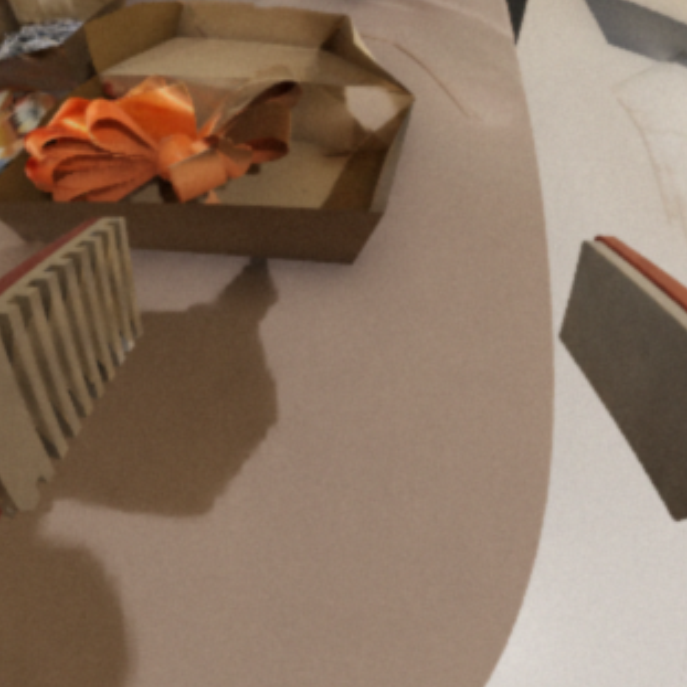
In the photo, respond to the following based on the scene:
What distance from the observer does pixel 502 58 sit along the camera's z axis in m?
0.301

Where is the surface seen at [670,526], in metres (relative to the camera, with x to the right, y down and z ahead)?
(0.505, 0.302, 0.578)

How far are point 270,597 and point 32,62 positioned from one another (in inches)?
13.82

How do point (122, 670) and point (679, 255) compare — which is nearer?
point (122, 670)

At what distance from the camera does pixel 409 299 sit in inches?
8.87

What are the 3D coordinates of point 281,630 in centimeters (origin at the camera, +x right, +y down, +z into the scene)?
(-2.5, 12.0, 17.1)

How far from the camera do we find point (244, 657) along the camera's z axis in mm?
165

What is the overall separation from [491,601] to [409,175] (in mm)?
222

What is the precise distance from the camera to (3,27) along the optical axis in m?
0.282

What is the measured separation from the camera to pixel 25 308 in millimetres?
42

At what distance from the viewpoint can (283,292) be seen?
22.3 cm

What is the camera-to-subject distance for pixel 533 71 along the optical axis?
0.917 metres

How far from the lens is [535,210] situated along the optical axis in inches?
9.79

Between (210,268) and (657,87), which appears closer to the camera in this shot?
(210,268)

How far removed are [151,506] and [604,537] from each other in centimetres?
63.9

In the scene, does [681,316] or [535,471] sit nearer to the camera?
[681,316]

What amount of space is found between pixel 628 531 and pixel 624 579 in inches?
2.94
